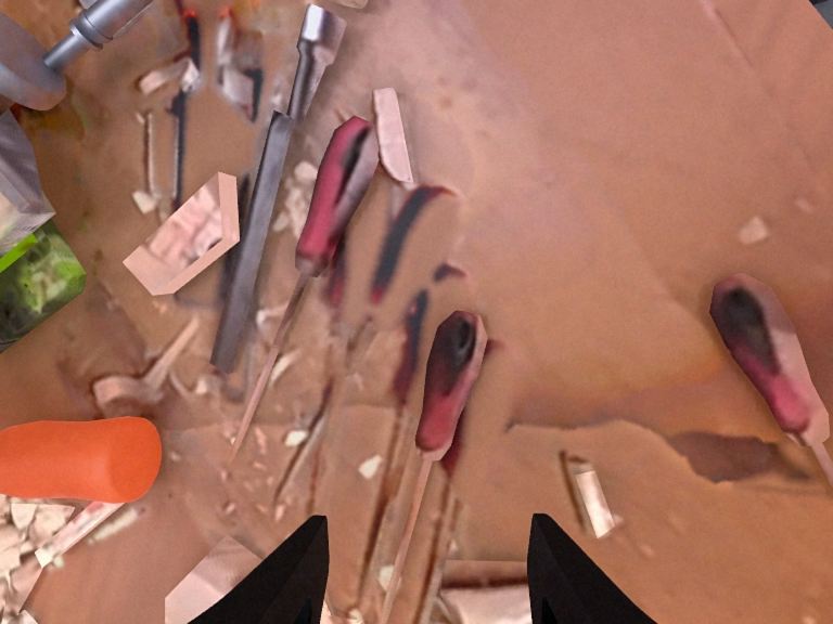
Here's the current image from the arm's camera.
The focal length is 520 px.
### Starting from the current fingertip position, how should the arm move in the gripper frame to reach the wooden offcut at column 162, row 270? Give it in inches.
4.2 inches to the left, 1.0 inches up and 4.2 inches forward

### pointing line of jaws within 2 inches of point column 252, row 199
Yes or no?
No

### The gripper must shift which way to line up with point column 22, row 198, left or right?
Left

